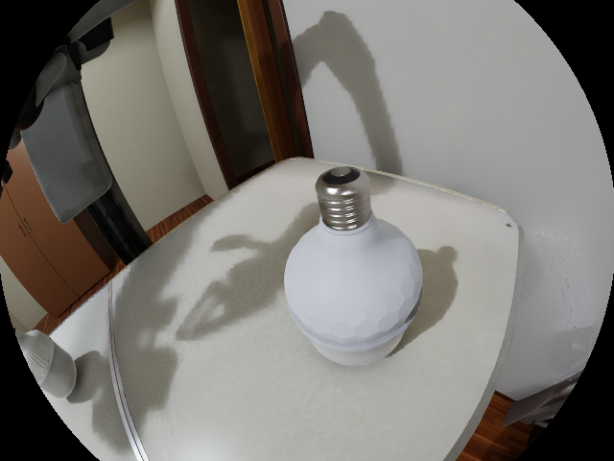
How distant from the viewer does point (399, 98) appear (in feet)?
1.107

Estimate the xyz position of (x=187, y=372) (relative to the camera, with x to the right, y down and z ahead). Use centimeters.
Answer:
(-13.6, 16.1, 17.9)

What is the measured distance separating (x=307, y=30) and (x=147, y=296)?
0.670 meters

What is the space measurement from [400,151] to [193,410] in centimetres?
54.8

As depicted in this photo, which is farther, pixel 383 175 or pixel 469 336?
pixel 383 175

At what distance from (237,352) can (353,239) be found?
0.185 m

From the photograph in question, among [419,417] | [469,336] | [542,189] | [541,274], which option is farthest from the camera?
[541,274]

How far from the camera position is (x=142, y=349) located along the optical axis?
20.4cm

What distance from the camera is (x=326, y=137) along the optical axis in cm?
55.0

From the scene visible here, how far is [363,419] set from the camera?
0.123 meters

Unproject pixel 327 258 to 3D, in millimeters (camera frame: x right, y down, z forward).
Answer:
(11, 15, 110)

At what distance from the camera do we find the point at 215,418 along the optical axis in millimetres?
137

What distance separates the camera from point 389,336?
110mm

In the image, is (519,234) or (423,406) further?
(519,234)

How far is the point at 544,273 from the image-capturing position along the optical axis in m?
0.237

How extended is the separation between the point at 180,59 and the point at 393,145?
5.234 feet

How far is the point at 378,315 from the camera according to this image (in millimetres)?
99
